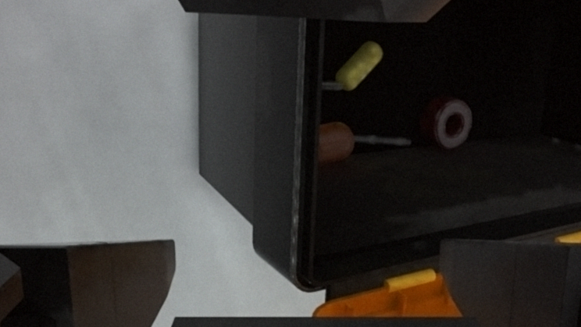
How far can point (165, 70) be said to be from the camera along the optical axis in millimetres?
352

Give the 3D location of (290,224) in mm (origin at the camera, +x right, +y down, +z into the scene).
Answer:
(0, 25, 243)

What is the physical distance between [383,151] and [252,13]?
1.197ft

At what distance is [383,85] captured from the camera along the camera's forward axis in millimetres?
432

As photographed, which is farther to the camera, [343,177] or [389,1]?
[343,177]

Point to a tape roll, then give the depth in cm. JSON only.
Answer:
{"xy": [439, 122], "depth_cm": 44.4}

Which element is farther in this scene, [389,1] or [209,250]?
[209,250]

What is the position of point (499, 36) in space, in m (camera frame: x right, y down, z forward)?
(0.168, -0.103, 0.479)

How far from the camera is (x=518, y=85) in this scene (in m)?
0.51

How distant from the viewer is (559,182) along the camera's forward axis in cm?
40.1

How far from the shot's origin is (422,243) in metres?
0.29

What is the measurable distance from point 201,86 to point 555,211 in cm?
22.1

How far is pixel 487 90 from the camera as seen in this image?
19.18 inches

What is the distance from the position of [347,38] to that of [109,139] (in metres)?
0.17

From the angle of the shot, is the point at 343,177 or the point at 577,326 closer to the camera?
the point at 577,326

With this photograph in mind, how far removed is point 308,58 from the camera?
0.746 feet

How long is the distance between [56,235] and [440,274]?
0.705 ft

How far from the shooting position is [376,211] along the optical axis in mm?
329
